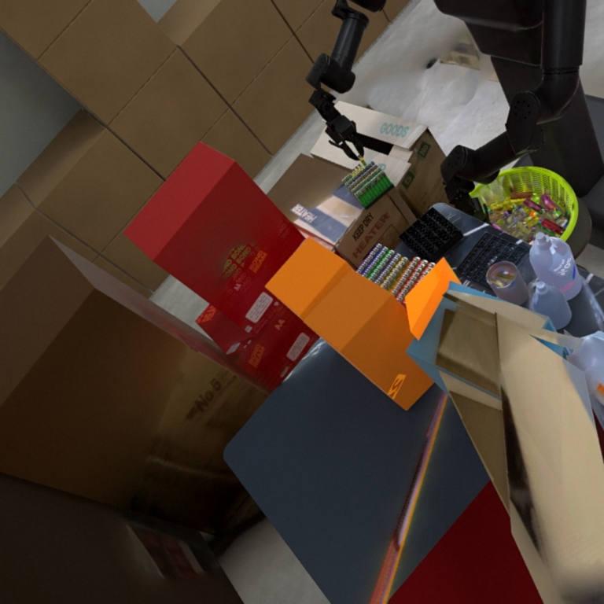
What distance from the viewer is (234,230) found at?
6.132 feet

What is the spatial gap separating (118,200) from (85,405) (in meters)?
1.515

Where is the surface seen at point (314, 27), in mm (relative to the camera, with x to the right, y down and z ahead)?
(67, -1425, 3242)

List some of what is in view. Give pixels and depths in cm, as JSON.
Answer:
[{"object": "orange product box", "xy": [381, 346], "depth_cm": 124.3}, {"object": "open box", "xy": [510, 356], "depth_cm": 106.3}, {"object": "yellow-green plastic basket", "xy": [564, 184], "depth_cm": 179.4}, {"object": "translucent jar", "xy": [502, 276], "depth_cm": 136.0}]

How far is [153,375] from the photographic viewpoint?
6.298ft

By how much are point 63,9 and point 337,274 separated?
2009mm

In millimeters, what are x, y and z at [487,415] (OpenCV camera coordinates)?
(311, 190, 1042)

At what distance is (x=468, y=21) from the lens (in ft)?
5.262

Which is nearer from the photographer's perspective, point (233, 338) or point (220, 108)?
point (233, 338)

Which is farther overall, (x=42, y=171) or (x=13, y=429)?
(x=42, y=171)

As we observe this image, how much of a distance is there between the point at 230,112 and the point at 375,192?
141.5 cm

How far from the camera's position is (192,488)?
223.3 centimetres

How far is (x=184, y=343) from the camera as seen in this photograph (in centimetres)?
194.2

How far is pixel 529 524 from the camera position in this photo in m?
0.919

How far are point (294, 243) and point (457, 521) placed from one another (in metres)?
1.075

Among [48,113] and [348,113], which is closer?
[348,113]

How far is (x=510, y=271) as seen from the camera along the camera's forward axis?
1.357 metres

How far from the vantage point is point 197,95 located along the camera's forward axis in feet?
10.017
